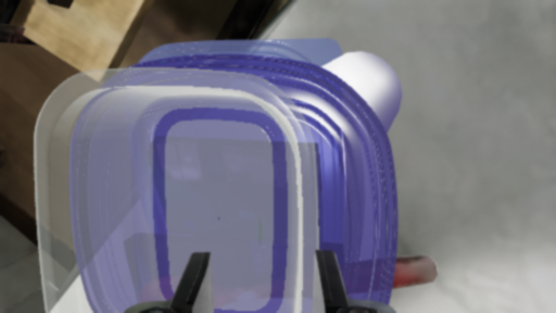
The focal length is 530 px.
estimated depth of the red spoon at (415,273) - 10.3 inches
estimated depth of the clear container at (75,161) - 8.9 inches
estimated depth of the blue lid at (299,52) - 10.2 inches
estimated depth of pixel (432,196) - 12.4 inches
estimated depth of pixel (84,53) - 21.2 inches
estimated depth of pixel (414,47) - 12.0 inches
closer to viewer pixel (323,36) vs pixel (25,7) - pixel (323,36)
